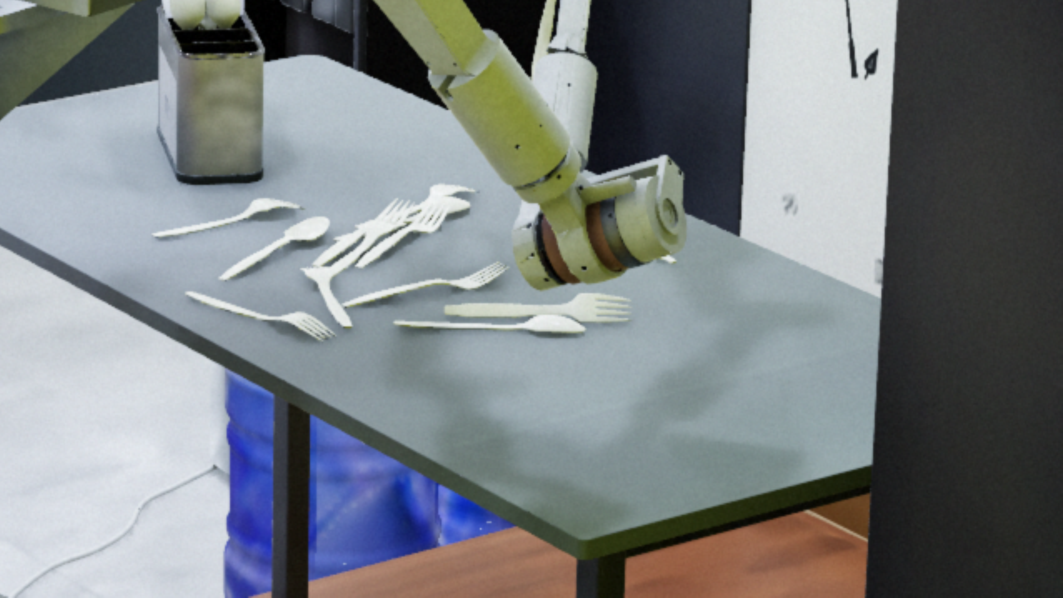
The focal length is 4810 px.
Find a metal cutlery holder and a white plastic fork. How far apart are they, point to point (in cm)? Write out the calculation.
Metal cutlery holder: at (192, 62), depth ≈ 460.5 cm
White plastic fork: at (325, 275), depth ≈ 437.5 cm
Gap in the image plane ≈ 24.2 cm
Depth gap = 460.5 − 437.5 = 23.0 cm
Total distance = √(gap in the image plane² + depth gap²) = √(24.2² + 23.0²) = 33.4 cm
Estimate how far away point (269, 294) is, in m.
4.358
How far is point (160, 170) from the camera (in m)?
4.689
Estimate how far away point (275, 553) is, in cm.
517.5
